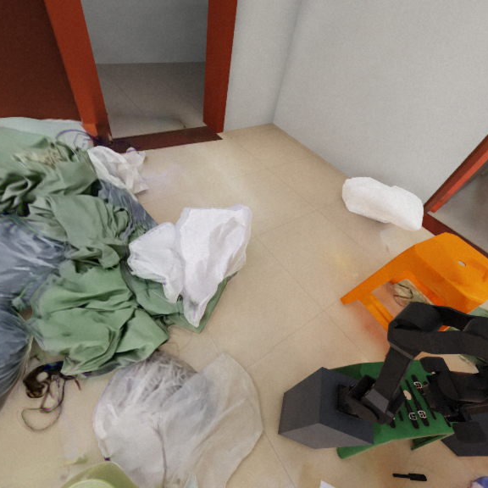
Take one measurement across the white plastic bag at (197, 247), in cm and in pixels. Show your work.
Real size ≈ 47.6 cm
Edge pixels: (162, 286), (238, 204)
Size in pixels = sqrt((238 - 162)^2 + (286 - 204)^2) = 112 px
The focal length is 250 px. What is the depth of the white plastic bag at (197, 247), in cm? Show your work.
Depth = focal length * real size / size in pixels = 250 * 47.6 / 112 = 106.2 cm
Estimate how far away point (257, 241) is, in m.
1.546
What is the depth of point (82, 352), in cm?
87.4
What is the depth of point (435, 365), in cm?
66.1
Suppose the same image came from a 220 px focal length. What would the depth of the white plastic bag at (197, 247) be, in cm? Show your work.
Depth = focal length * real size / size in pixels = 220 * 47.6 / 112 = 93.5 cm
